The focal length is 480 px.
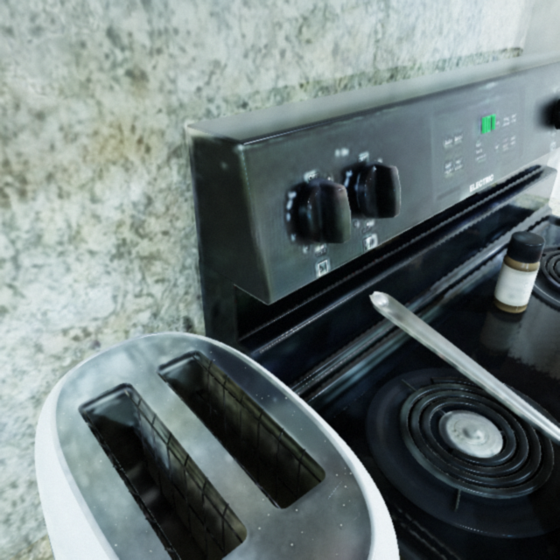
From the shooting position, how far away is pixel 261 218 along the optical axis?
367 mm

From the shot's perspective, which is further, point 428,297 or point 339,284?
point 428,297

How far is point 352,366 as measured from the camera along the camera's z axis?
556mm

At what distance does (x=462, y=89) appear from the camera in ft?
1.752

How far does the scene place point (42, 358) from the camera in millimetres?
374

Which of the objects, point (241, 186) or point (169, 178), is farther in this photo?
point (169, 178)

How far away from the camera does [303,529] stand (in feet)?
0.830

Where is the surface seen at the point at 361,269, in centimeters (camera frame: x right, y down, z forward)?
(9.6, -1.3, 56.1)

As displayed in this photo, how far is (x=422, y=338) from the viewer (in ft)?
1.503

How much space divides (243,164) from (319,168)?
8.1 centimetres

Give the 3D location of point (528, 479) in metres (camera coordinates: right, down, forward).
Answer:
(0.226, 0.182, 0.436)

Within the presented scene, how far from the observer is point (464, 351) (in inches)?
23.18

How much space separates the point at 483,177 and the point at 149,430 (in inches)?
19.79

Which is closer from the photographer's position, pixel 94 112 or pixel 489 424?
pixel 94 112

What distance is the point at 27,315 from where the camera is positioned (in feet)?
1.153

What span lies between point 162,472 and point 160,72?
29.6 centimetres

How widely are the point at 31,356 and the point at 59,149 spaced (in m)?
0.159
